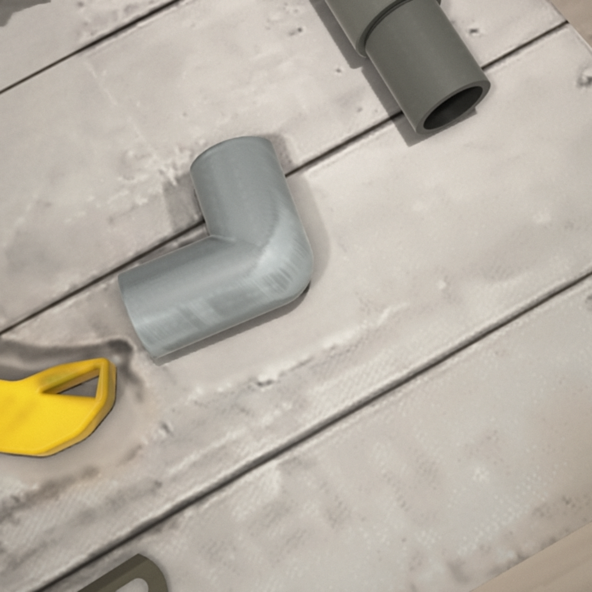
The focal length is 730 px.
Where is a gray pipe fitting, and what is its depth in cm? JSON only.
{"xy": [428, 69], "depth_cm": 23.4}
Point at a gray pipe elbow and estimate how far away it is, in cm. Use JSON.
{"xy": [276, 260], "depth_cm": 21.8}
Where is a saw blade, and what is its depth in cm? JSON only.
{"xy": [121, 575], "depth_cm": 22.0}
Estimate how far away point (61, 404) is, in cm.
22.3
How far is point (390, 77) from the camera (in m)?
0.244
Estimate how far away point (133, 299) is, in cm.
21.6
